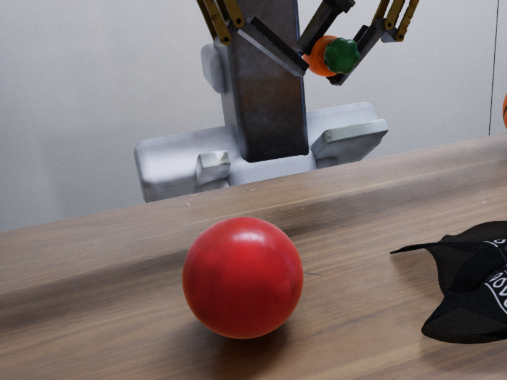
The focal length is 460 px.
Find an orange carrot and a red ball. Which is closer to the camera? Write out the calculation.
Orange carrot: at (331, 62), depth ≈ 43.1 cm
Red ball: at (261, 292), depth ≈ 25.8 cm
Comparison: 25.8 < 43.1
Answer: red ball
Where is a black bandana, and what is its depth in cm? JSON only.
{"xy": [499, 274], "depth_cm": 30.2}
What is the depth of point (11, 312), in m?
0.365
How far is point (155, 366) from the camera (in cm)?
28.2
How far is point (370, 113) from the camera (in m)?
0.982
